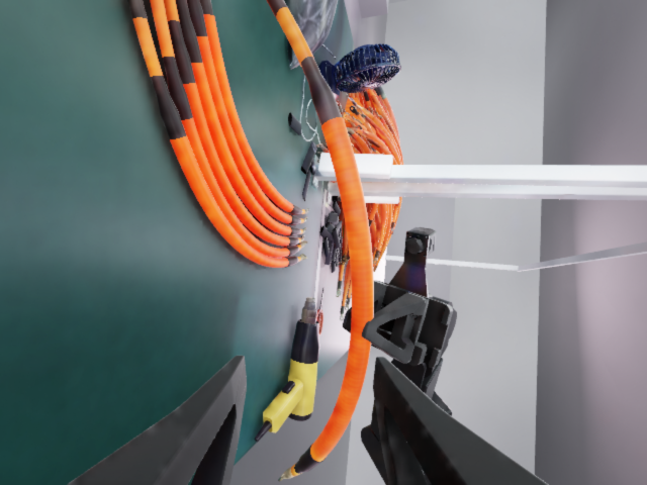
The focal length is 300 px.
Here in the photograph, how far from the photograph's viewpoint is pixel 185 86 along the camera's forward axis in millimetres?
319

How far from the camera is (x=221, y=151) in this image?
0.384 meters

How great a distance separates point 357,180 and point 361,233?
4.3 centimetres

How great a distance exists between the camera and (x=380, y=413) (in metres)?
0.096

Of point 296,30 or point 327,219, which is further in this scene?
point 327,219

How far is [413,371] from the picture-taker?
0.408 m

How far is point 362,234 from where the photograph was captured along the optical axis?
24.4cm

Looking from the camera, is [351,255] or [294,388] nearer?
[351,255]

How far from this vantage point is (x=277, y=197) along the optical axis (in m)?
0.547

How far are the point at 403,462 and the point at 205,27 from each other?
42.5 cm

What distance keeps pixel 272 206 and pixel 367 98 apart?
0.759 meters

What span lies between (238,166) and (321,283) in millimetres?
568

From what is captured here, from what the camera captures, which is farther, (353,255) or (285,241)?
(285,241)

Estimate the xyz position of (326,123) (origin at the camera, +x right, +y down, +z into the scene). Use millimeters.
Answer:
(2, -94, 240)

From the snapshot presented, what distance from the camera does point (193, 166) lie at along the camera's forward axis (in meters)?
0.332

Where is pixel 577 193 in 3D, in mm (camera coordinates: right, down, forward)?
(599, -116, 744)

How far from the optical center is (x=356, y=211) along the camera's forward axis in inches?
9.50
